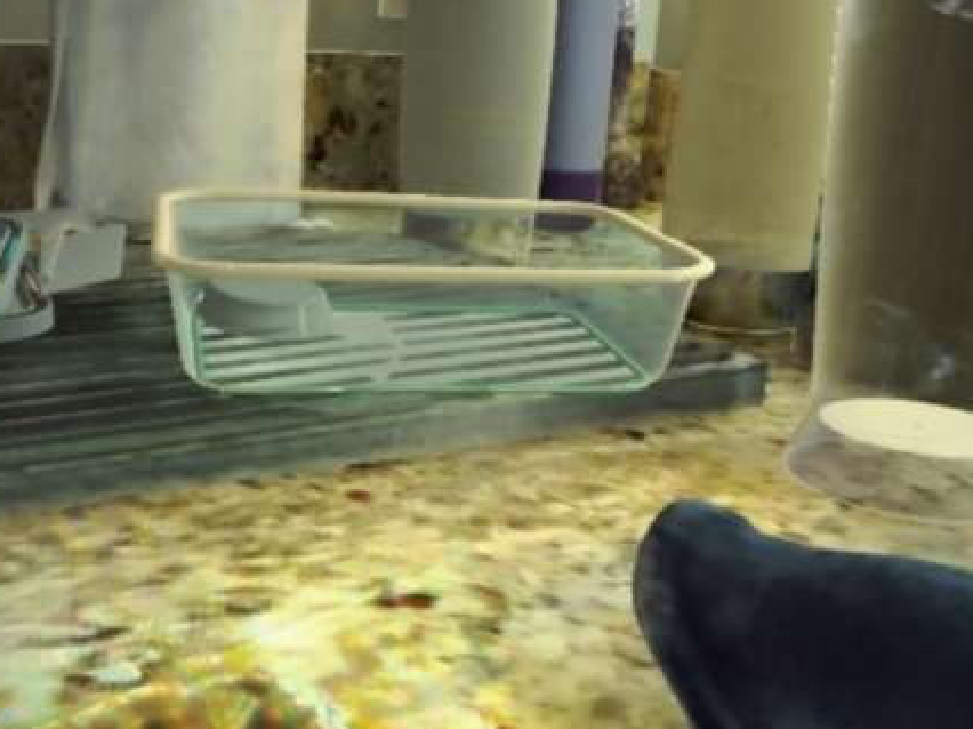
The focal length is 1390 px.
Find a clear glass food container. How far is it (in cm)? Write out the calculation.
Location: (453, 284)
Edges: (171, 291), (692, 291)
Span in the image = 692 - 171 = 521 px
True span: about 18.4 cm
Depth = focal length * true span / span in the image = 1390 * 18.4 / 521 = 49.1 cm
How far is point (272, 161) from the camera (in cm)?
80.4
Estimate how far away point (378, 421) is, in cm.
47.6
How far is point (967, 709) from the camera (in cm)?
27.7
